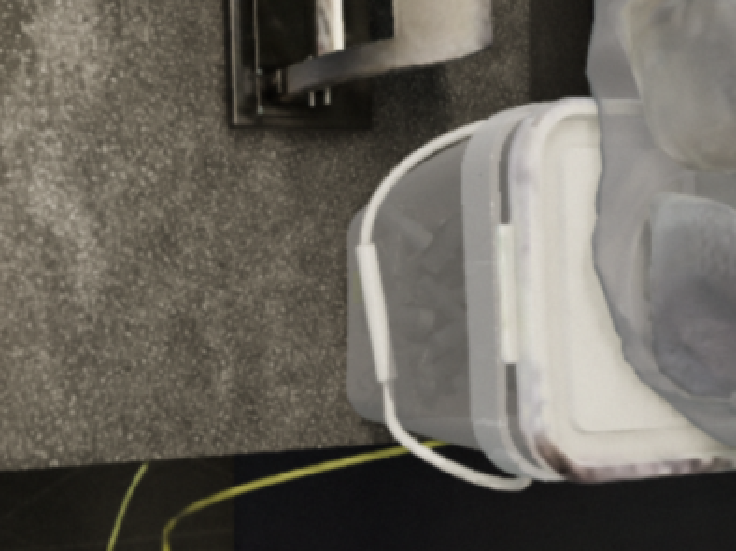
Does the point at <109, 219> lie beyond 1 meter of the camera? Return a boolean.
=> False
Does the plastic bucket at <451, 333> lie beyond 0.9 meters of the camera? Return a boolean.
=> False
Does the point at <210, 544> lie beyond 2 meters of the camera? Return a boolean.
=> False
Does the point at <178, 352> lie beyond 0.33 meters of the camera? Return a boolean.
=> True
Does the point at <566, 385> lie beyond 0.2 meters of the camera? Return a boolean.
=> True
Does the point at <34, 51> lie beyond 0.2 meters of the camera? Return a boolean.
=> True
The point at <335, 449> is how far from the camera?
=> About 1.204 meters
